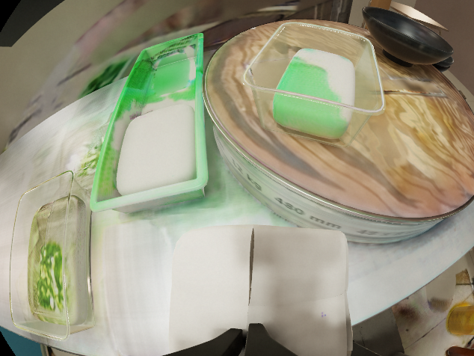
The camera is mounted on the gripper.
### wrist camera vertical offset from the gripper axis to the black bowl at (401,48)
Report lengths in centimetres. Use a full sentence.
Looking through the wrist camera, the vertical separation between the gripper's forward line and the black bowl at (401,48) is 28.4 centimeters up.

### How far apart sideways are the gripper tips and the clear plastic tub at (291,38), and in what direction? Report lengths in centimetres. Use a full sentence.
Taken left-right from the claw, the clear plastic tub at (291,38) is located 3.9 centimeters right.

### Looking at this frame, should the TCP go left to align with the black bowl at (401,48)? Write 1 for yes and 0 for no.
0

### Along the approach vector, what's the offset from the TCP to the clear plastic tub at (291,38)? Report lengths in centimetres. Use a full sentence.
To be level with the clear plastic tub at (291,38), the gripper must still advance 13.4 centimeters.

### Would the gripper still be short of the black bowl at (401,48) after advancing 5 centimeters in the direction it points? Write 1 for yes and 0 for no.
1

### To get the clear plastic tub at (291,38) straight ahead of the gripper, up or down in its camera view? Use a full sentence.
For the jaws to point directly at the clear plastic tub at (291,38), the camera frame direction is up.

